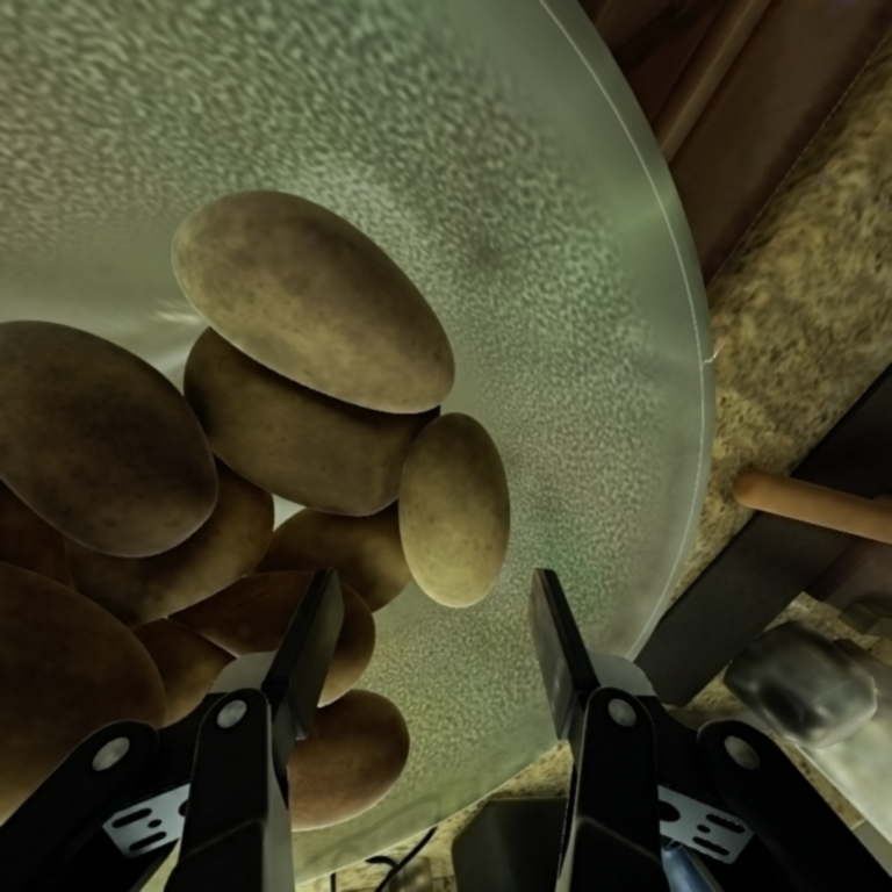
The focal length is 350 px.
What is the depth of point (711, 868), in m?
0.064
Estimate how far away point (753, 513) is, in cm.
29.0
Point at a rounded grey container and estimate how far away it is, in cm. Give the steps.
Position in the image: (783, 669)
Opposite edges: (766, 726), (839, 648)
Apparent span = sqrt((839 - 766)^2 + (726 - 648)^2) = 107 px
Actual span: about 11.0 cm
Depth = focal length * actual span / apparent span = 350 * 11.0 / 107 = 36.0 cm
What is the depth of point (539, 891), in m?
0.330
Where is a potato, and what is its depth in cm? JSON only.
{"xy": [451, 464], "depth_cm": 12.2}
